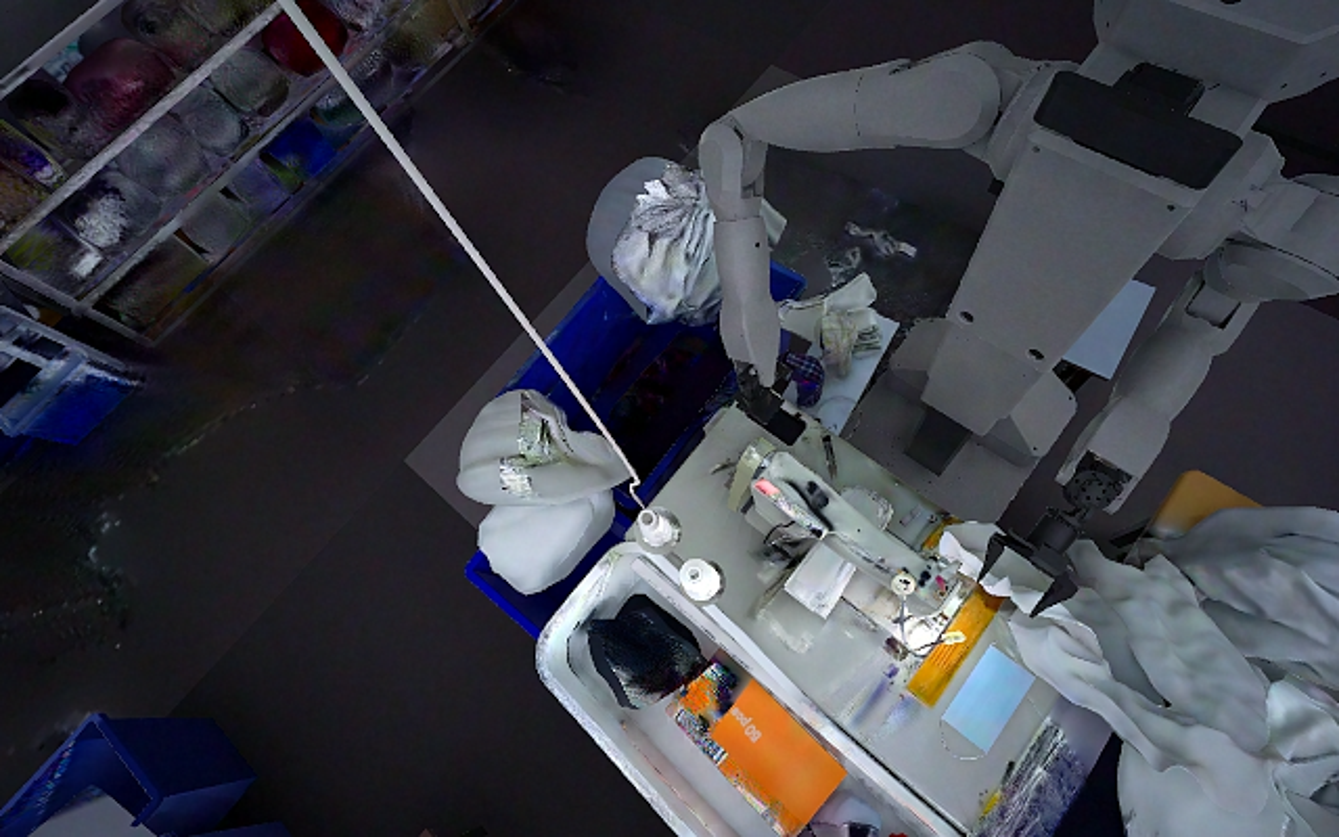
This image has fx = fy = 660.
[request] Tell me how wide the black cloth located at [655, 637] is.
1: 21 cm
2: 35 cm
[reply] 1
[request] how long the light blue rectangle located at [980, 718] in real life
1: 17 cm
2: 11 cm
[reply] 1
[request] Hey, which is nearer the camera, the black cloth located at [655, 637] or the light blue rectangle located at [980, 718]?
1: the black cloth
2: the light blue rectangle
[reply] 2
